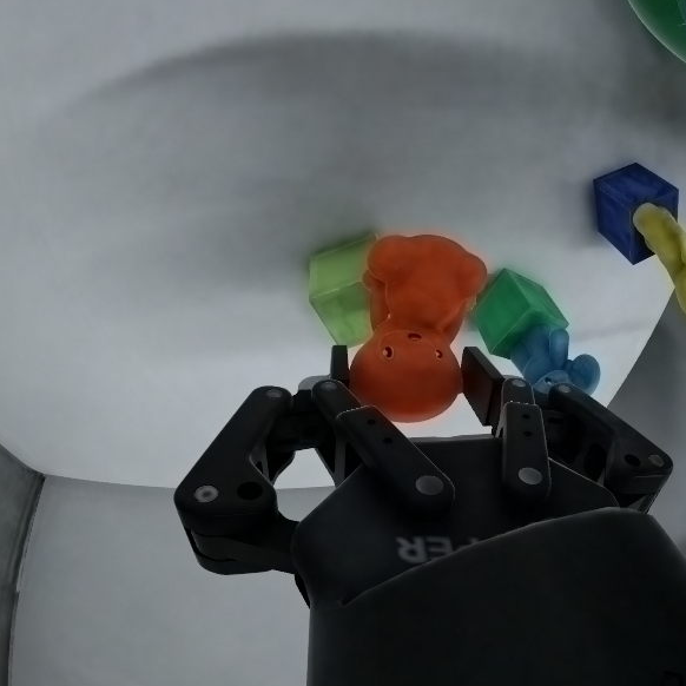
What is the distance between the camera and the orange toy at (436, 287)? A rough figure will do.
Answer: roughly 15cm
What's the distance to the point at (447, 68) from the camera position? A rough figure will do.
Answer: roughly 17cm
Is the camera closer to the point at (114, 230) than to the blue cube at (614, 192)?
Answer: no
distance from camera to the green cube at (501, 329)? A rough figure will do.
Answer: roughly 27cm
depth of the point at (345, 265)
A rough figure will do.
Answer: roughly 24cm
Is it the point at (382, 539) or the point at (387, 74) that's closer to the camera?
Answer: the point at (382, 539)
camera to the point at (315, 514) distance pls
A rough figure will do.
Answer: roughly 7cm
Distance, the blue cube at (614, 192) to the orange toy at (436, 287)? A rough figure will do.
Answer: roughly 19cm
